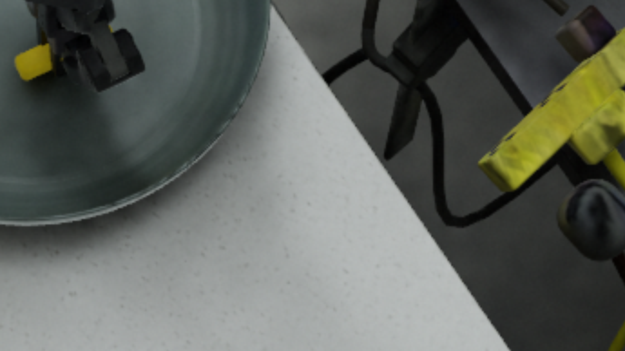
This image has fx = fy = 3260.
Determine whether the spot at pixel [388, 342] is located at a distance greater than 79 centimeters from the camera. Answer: Yes
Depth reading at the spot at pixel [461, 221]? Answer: Approx. 221 centimeters
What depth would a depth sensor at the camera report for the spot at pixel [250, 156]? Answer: Approx. 168 centimeters
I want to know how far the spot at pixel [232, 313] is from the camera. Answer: Approx. 164 centimeters
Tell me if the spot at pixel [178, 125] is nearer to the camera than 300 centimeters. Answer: Yes
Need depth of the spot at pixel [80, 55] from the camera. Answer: Approx. 158 centimeters
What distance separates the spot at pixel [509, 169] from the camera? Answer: Approx. 175 centimeters
